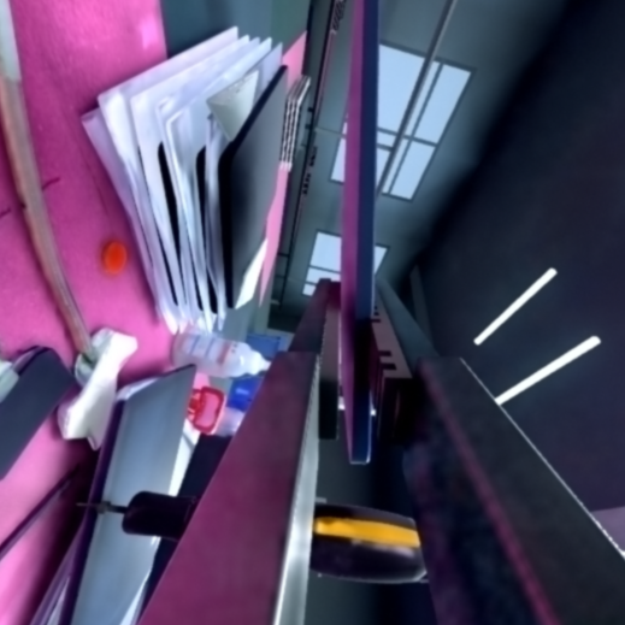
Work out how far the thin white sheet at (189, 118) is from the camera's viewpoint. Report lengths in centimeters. 18.3 cm
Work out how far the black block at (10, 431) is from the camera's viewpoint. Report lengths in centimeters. 16.2 cm
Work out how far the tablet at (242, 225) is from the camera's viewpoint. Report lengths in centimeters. 28.8 cm
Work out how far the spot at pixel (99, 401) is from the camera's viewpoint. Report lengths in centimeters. 22.5 cm
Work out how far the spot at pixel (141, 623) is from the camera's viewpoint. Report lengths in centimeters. 1.5 cm
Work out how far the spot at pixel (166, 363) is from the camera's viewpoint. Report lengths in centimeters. 37.9 cm
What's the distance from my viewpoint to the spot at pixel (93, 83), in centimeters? 17.6 cm
